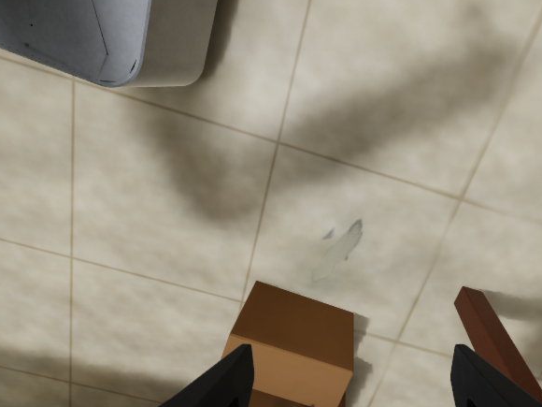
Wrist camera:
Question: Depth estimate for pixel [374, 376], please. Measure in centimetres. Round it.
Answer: 86 cm.

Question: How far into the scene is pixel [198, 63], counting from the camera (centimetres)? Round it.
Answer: 63 cm.

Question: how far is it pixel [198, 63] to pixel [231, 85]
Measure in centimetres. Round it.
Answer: 9 cm.

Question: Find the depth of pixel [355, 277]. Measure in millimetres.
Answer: 778 mm.

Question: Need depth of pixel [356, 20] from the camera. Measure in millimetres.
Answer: 607 mm.

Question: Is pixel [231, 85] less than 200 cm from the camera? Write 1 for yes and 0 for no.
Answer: 1

